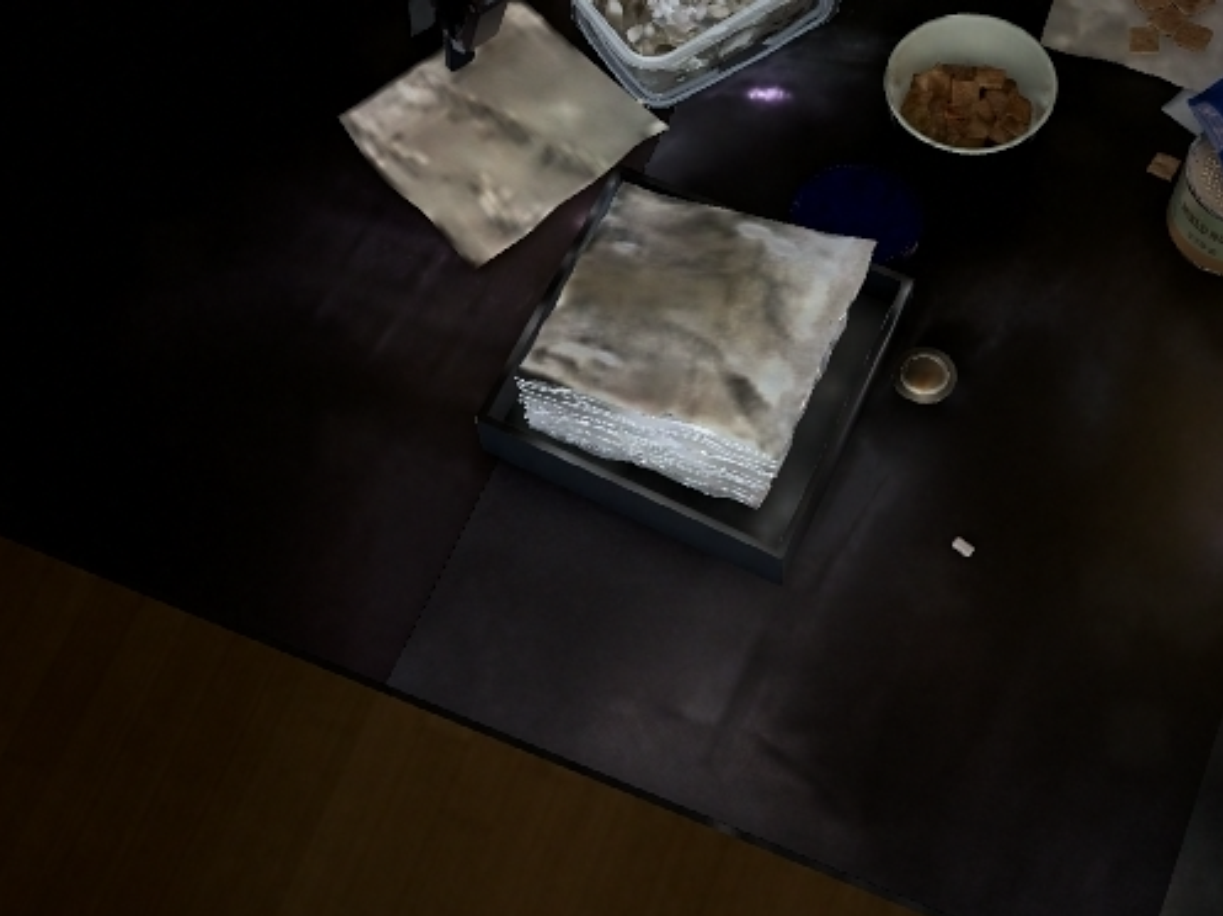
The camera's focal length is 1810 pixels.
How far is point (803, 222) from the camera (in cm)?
123.9
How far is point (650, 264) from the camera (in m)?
1.15
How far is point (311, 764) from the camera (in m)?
1.88
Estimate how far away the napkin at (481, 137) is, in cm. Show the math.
Real size: about 17.2 cm
Edge pixels: (404, 196), (587, 58)
Size in the image = sqrt((587 - 404)^2 + (196 - 58)^2) = 229 px
Distance = focal length * real size / size in the image = 1810 * 17.2 / 229 = 135.9 cm
